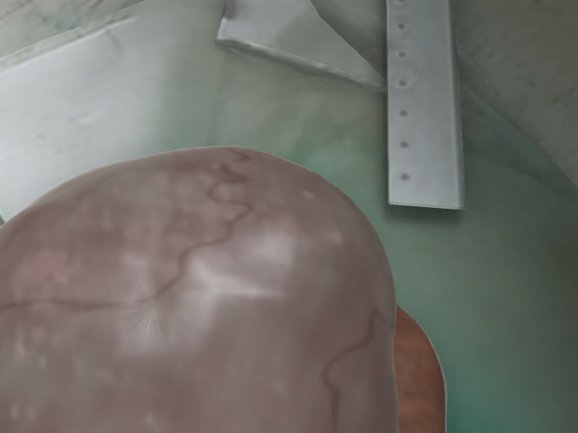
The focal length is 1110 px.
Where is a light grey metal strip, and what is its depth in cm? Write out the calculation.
Location: (413, 145)
Edge pixels: (387, 105), (460, 104)
Size in pixels = sqrt((460 - 387)^2 + (105 - 104)^2) = 73 px
True size: about 1.4 cm
Depth = focal length * true size / size in pixels = 1110 * 1.4 / 73 = 21.3 cm
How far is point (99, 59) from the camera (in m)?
0.216
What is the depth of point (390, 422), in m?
0.135
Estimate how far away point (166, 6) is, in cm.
22.4
